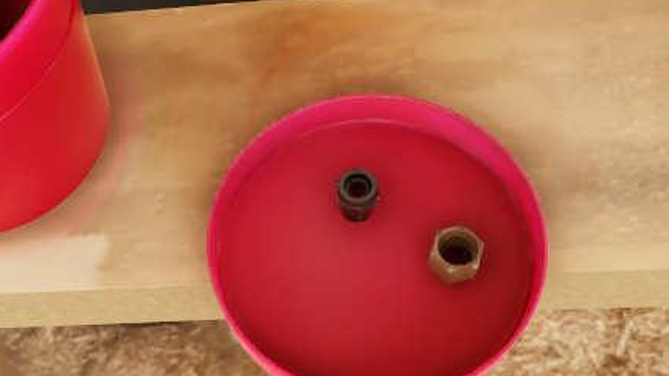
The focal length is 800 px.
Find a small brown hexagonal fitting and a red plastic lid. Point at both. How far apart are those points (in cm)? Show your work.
Small brown hexagonal fitting: pixel (463, 240), depth ≈ 28.9 cm
Red plastic lid: pixel (331, 316), depth ≈ 28.9 cm
Offset in the image plane ≈ 5.5 cm
Depth offset = 28.9 - 28.9 = 0.0 cm
Straight-line distance = √(offset in the image plane² + depth offset²) = √(5.5² + 0.0²) = 5.5 cm
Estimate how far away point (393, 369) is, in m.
0.278
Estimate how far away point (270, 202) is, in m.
0.312
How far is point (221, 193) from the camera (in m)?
0.299
